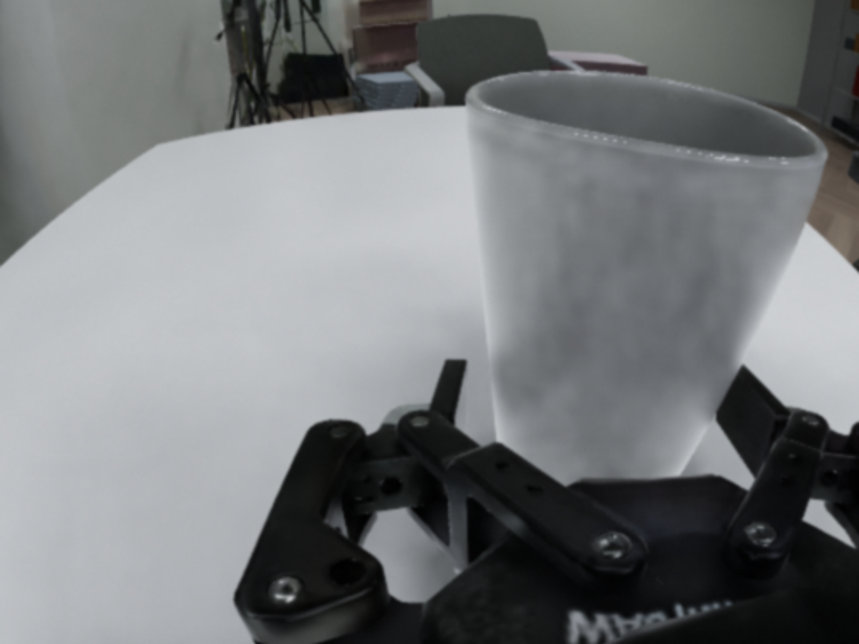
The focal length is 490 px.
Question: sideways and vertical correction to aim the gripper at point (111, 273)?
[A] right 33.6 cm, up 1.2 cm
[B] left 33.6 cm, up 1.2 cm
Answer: B

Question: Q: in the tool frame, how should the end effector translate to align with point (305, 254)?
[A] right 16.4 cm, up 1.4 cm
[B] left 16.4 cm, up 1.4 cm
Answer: B

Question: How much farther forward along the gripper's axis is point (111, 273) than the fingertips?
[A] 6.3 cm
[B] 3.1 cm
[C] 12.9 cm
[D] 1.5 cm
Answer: C

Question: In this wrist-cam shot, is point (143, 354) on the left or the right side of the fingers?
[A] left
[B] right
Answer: A

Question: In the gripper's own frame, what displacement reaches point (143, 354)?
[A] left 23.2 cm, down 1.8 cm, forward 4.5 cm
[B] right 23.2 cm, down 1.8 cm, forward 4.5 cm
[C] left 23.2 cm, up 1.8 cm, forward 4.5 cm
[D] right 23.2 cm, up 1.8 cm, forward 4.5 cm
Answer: A

